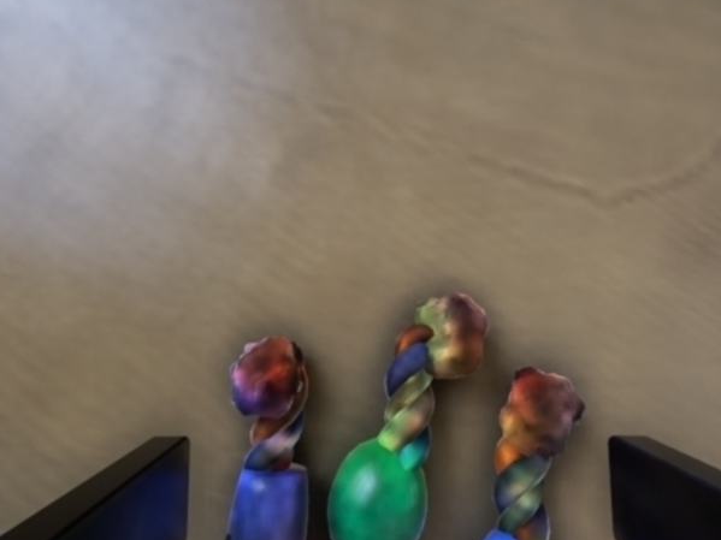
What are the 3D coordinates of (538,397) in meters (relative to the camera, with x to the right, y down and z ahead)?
(0.039, 0.028, 0.076)

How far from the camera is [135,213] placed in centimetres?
9.1

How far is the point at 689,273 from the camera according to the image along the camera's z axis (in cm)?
9.2

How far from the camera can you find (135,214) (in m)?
0.091

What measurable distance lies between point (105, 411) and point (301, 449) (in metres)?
0.051

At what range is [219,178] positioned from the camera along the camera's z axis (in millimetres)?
92

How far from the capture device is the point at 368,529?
0.212 feet

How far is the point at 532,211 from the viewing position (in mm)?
93

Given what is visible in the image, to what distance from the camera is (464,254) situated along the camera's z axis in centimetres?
9.1

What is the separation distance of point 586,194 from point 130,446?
0.135 metres

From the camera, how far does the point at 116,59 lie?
9.5cm

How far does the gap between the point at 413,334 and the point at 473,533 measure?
5.3 centimetres

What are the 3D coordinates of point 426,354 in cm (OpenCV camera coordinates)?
(1.5, 1.9, 7.7)

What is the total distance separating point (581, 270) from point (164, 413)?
114 mm

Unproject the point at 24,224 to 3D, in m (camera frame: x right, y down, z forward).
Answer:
(-0.089, -0.012, 0.090)

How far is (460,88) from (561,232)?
0.048 metres

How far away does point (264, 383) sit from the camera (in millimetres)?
76

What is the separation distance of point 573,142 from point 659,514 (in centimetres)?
8.5
